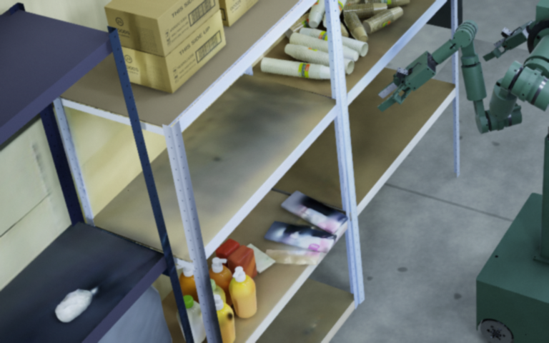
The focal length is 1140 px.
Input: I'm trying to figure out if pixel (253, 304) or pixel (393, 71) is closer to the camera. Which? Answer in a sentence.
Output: That would be pixel (253, 304).
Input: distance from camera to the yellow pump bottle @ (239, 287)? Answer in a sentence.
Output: I'd estimate 3.80 m.
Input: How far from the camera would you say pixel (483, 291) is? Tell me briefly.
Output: 4.14 m.
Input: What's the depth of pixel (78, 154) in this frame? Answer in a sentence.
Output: It's about 3.43 m away.
